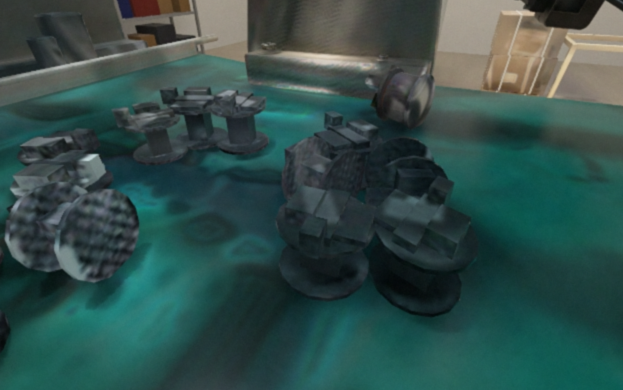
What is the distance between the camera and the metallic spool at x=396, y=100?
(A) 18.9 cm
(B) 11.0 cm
(A) 18.9 cm

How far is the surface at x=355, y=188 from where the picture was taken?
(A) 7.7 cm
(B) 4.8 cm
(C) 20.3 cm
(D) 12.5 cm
(D) 12.5 cm

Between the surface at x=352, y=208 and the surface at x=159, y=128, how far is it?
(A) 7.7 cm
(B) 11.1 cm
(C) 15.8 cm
(B) 11.1 cm

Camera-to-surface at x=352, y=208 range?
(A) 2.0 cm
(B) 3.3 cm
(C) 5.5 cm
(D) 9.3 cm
(D) 9.3 cm

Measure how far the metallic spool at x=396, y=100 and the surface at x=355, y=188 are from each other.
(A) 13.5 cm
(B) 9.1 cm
(B) 9.1 cm

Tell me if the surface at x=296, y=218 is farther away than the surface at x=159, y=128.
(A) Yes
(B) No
(B) No

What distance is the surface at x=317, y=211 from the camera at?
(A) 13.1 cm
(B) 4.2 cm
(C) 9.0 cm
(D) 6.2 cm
(C) 9.0 cm

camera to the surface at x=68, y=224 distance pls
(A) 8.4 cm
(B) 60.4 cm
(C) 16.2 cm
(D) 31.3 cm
(A) 8.4 cm

